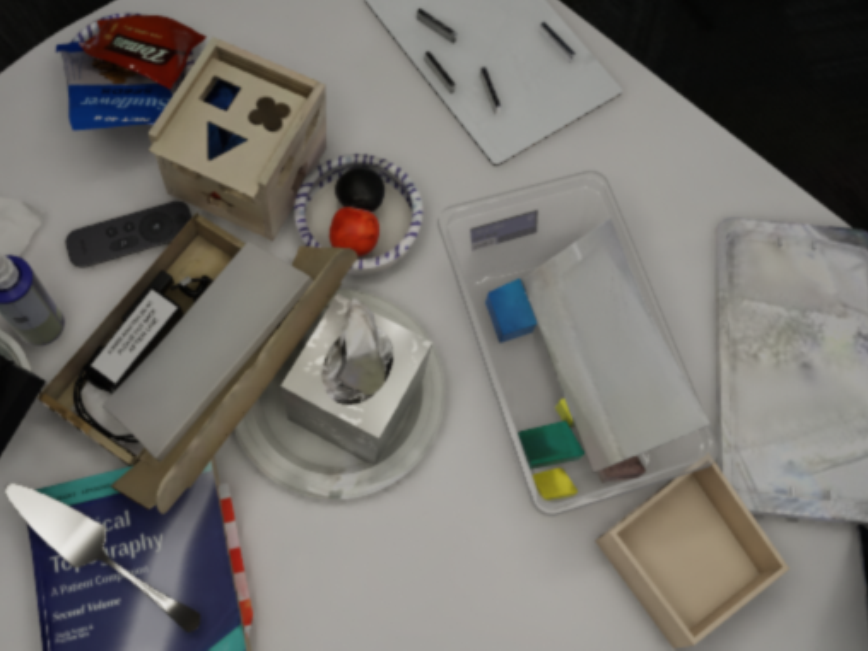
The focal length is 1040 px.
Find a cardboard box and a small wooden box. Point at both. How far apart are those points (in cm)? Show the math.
Cardboard box: at (144, 482), depth ≈ 100.4 cm
Small wooden box: at (668, 549), depth ≈ 109.3 cm
Difference in the image plane ≈ 53.5 cm
Depth difference = 109.3 - 100.4 = 8.9 cm
Straight-line distance = √(difference in the image plane² + depth difference²) = √(53.5² + 8.9²) = 54.2 cm
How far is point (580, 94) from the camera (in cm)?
131.8
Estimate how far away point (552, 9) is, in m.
1.370
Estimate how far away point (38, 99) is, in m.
1.271
